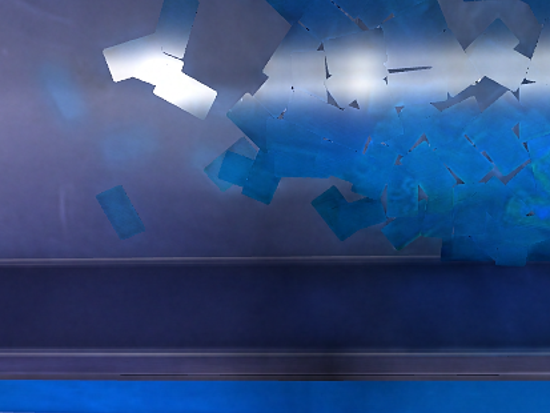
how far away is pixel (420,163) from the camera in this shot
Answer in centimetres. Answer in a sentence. Looking through the camera, pixel (420,163) is about 11.4 cm away.
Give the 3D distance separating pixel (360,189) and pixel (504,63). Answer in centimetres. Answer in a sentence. As the crow flies, pixel (360,189) to pixel (504,63) is 4.3 cm.
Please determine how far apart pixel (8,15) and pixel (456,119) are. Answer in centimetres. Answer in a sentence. Pixel (8,15) and pixel (456,119) sit about 10.5 cm from each other.
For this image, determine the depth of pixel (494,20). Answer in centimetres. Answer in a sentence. Looking through the camera, pixel (494,20) is about 10.4 cm away.
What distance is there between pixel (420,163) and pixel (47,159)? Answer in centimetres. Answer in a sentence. The real-world distance between pixel (420,163) and pixel (47,159) is approximately 9.1 cm.
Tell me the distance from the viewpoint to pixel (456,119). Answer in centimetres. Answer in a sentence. The z-distance from the camera to pixel (456,119) is 11.0 cm.
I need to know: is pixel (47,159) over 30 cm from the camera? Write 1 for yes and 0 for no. 0
